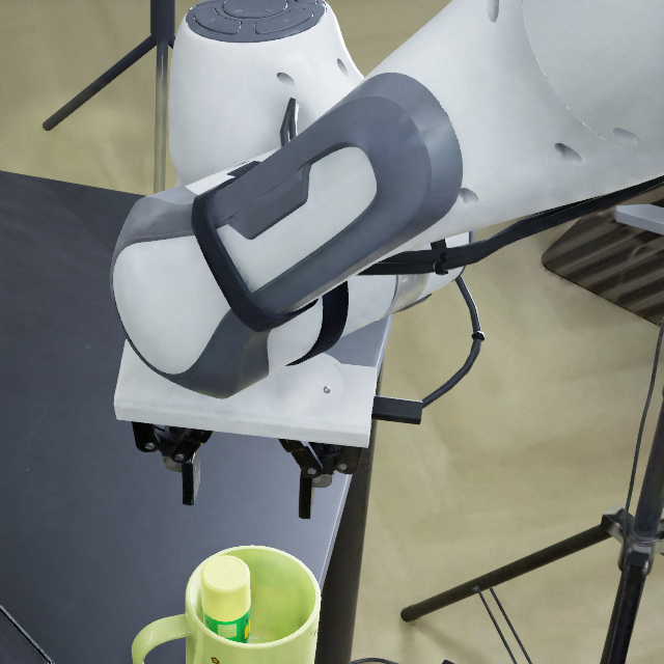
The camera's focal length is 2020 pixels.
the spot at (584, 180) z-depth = 0.76 metres
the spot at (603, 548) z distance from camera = 2.46 metres
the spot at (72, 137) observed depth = 3.00 metres
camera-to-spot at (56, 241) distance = 1.68 metres
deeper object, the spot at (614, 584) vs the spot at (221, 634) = the spot at (614, 584)
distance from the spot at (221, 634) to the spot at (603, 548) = 1.24 metres
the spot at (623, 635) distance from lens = 1.93 metres
